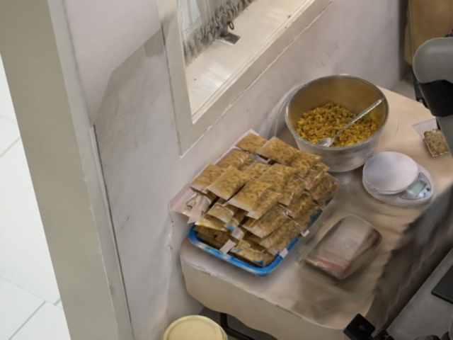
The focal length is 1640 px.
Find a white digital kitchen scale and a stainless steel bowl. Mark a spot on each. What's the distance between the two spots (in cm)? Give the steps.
White digital kitchen scale: at (400, 173), depth ≈ 329.0 cm
Stainless steel bowl: at (347, 157), depth ≈ 327.8 cm
Offset in the image plane ≈ 11.1 cm
Depth offset = 329.0 − 327.8 = 1.2 cm
Distance = √(offset in the image plane² + depth offset²) = √(11.1² + 1.2²) = 11.2 cm
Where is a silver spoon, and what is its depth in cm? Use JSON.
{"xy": [329, 142], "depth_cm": 333.7}
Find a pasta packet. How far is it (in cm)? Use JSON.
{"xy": [280, 150], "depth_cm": 322.4}
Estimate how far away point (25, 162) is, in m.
3.860
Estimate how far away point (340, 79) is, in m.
3.381
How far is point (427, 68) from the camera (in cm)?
256.2
